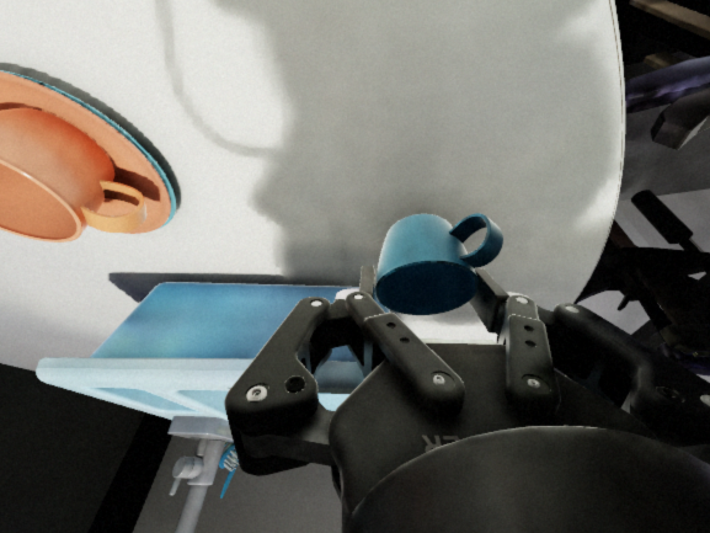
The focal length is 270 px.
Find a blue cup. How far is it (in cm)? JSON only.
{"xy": [406, 283], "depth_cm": 18.6}
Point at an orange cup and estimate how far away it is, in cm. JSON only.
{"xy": [35, 156], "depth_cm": 11.6}
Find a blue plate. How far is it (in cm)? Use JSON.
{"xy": [170, 191], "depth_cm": 16.4}
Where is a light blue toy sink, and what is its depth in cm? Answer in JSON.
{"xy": [172, 399], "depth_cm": 21.7}
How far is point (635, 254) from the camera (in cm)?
33.5
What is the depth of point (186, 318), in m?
0.219
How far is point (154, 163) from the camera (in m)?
0.149
